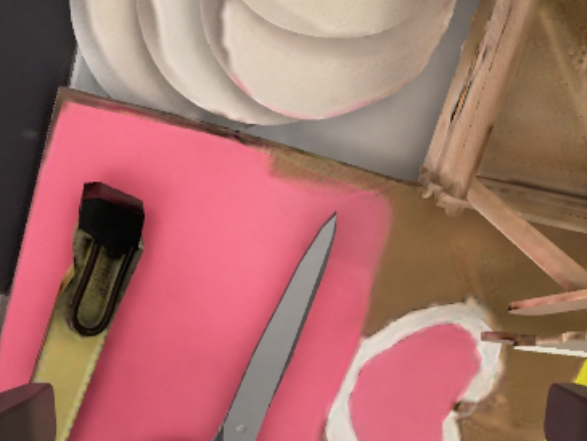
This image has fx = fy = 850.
[request] Tell me the distance between the camera and the yellow craft knife located at (92, 303). Answer in cm.
[reply] 27
[request] Depth comparison between the wooden stick house located at (555, 95) and the spot at (542, 348): which is farther?
[reply] wooden stick house located at (555, 95)
[request] Which is the more faraway one, the black-handled scissors located at (254, 390) or the pale round disc located at (250, 50)?
[reply] black-handled scissors
